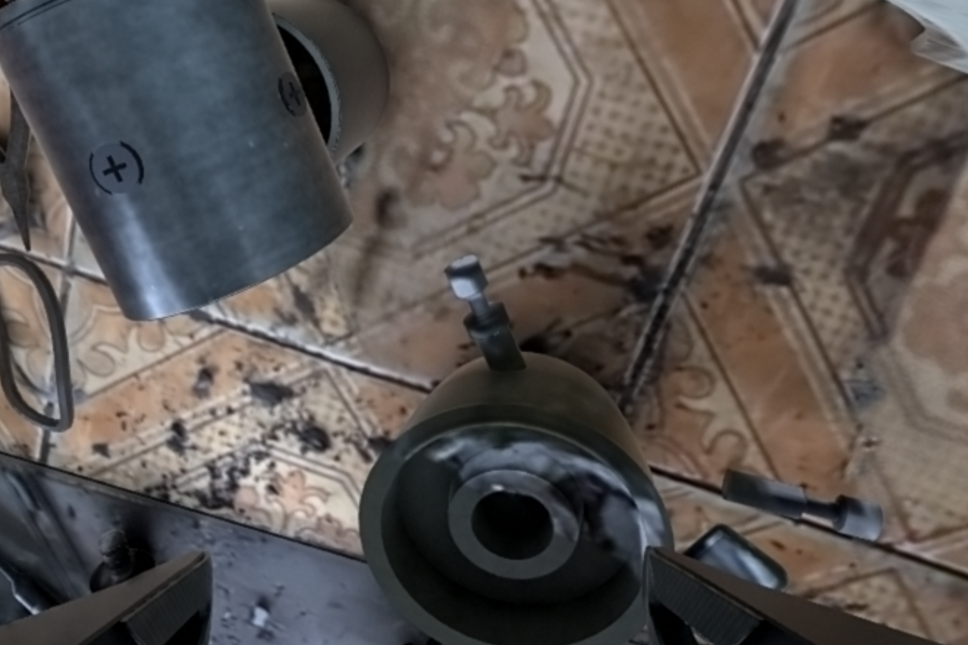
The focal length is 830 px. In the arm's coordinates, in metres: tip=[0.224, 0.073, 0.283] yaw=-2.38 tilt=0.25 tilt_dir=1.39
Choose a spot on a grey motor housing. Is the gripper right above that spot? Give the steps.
Grey motor housing: at (225, 145)
Going straight down, the gripper lands at: (513, 250)
Offset right in the picture: about -0.074 m
Offset up in the picture: about 0.082 m
Picture right, in the arm's axes = (cos(yaw), sin(yaw)) = (cos(-2.38), sin(-2.38)) = (-0.724, -0.690)
Picture up, in the arm's axes = (-sin(yaw), cos(yaw)) = (0.690, -0.724)
Move = offset right * picture right + offset up * picture up = -0.074 * (-0.724, -0.690) + 0.082 * (0.690, -0.724) = (0.110, -0.008) m
Target = tip + move = (0.224, 0.073) + (0.110, -0.008) = (0.334, 0.065) m
Length of the move = sqrt(0.110^2 + (-0.008)^2) = 0.110 m
Lined up (within 0.02 m)? 0.110 >= 0.02, so no
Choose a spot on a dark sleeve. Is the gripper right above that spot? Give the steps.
Dark sleeve: at (320, 27)
Going straight down, the gripper lands at: (513, 250)
Offset right in the picture: about -0.074 m
Offset up in the picture: about 0.108 m
Picture right, in the arm's axes = (cos(yaw), sin(yaw)) = (cos(-2.38), sin(-2.38)) = (-0.724, -0.690)
Picture up, in the arm's axes = (-sin(yaw), cos(yaw)) = (0.690, -0.724)
Move = offset right * picture right + offset up * picture up = -0.074 * (-0.724, -0.690) + 0.108 * (0.690, -0.724) = (0.128, -0.027) m
Target = tip + move = (0.224, 0.073) + (0.128, -0.027) = (0.352, 0.046) m
Length of the move = sqrt(0.128^2 + (-0.027)^2) = 0.131 m
Lined up (within 0.02 m)? 0.131 >= 0.02, so no
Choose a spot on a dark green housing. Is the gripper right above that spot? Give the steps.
Dark green housing: at (506, 522)
Going straight down, the gripper lands at: (513, 250)
Offset right in the picture: about 0.005 m
Offset up in the picture: about -0.117 m
Picture right, in the arm's axes = (cos(yaw), sin(yaw)) = (cos(-2.38), sin(-2.38)) = (-0.724, -0.690)
Picture up, in the arm's axes = (-sin(yaw), cos(yaw)) = (0.690, -0.724)
Move = offset right * picture right + offset up * picture up = 0.005 * (-0.724, -0.690) + (-0.117) * (0.690, -0.724) = (-0.084, 0.081) m
Target = tip + move = (0.224, 0.073) + (-0.084, 0.081) = (0.140, 0.154) m
Length of the move = sqrt((-0.084)^2 + 0.081^2) = 0.117 m
Lined up (within 0.02 m)? 0.117 >= 0.02, so no
